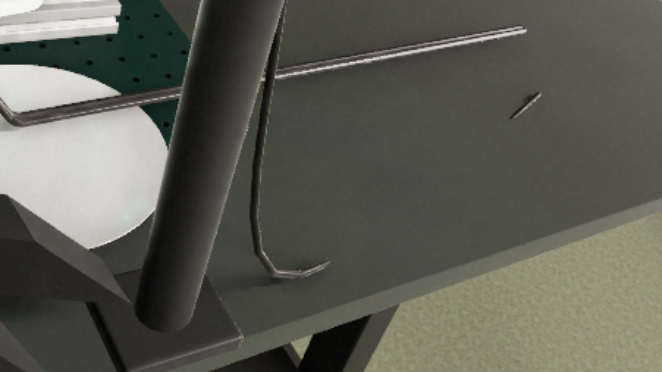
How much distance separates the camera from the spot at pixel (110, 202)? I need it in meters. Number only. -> 0.497
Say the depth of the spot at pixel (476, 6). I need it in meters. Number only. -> 0.873
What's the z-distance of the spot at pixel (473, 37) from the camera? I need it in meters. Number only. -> 0.770
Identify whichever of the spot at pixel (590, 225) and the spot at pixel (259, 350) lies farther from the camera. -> spot at pixel (590, 225)
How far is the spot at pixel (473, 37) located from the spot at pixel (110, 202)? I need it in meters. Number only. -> 0.406
